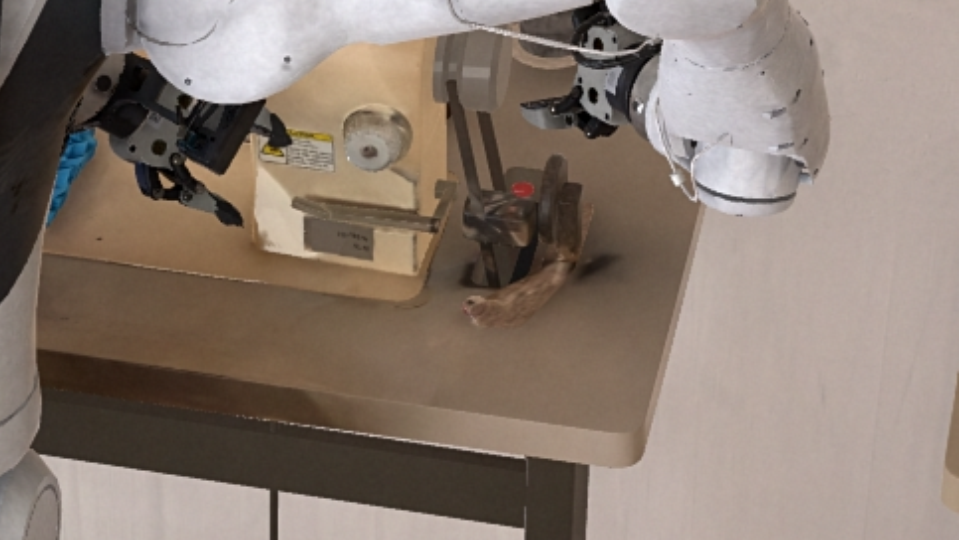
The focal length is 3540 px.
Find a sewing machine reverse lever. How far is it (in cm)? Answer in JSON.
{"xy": [358, 215], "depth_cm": 273.3}
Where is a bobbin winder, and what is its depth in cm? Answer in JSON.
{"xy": [568, 239], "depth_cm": 277.6}
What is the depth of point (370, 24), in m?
2.23
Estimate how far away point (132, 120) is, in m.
2.61
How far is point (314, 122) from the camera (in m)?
2.72
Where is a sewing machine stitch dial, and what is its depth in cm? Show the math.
Position in the image: (362, 135)
Endpoints: (345, 131), (396, 156)
Size in the image = √((396 − 345)² + (156 − 131)²) = 57 px
Real size ≈ 4.4 cm
Distance = focal length × real size / size in the image = 3540 × 4.4 / 57 = 273.3 cm
